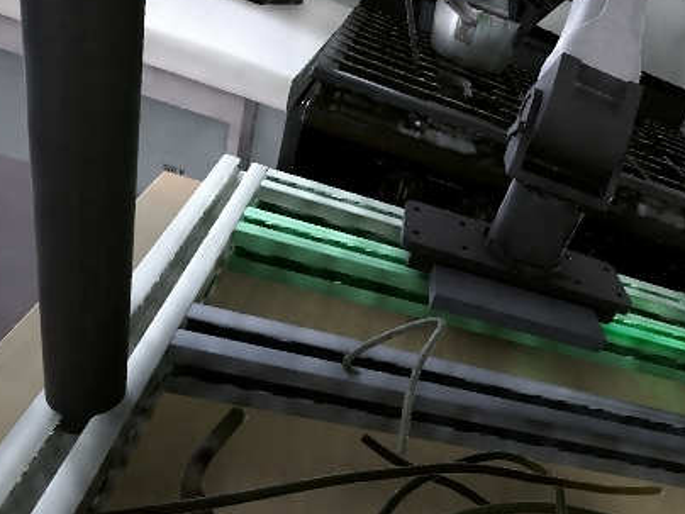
Work out how far pixel (48, 321) is from the camera's viewpoint. Answer in centimetres. -> Roughly 23.2 cm from the viewpoint.
Ranking the stove at (502, 95) and pixel (628, 501) by distance from the camera, which comes out farther? -> The stove at (502, 95) is further.
Could you work out the distance between the silver pot at (485, 39) and the stove at (502, 95) (centimetres)? -> Roughly 8.5 cm in a straight line.
Pixel (68, 270) or the silver pot at (485, 39): which one is nearer the camera? -> Pixel (68, 270), I think.
I want to know how far pixel (618, 34) is from pixel (48, 321). Answer in centimetres. -> The distance is about 38.3 cm.
Pixel (307, 350) or pixel (372, 272): which one is nearer the camera? -> It looks like pixel (307, 350) is nearer.
Which would the camera see as farther away: pixel (672, 177) or pixel (618, 34)? -> Pixel (672, 177) is further away.
